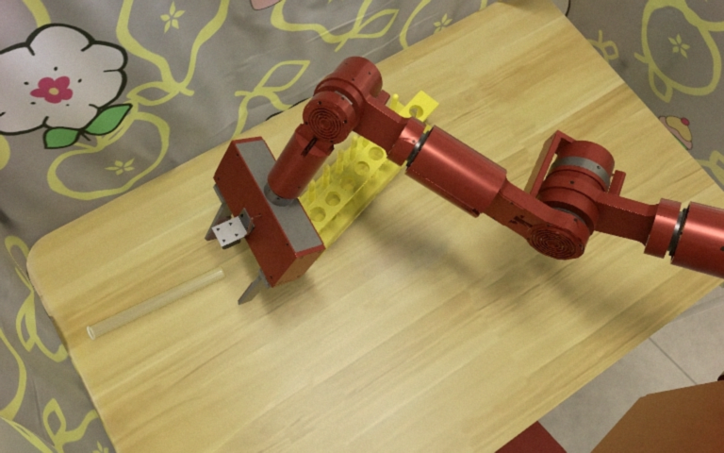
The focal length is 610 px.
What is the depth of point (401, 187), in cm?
94.5
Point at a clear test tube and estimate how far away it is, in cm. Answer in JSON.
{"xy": [100, 327], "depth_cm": 82.4}
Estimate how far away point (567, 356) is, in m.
0.868
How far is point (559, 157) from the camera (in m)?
0.671
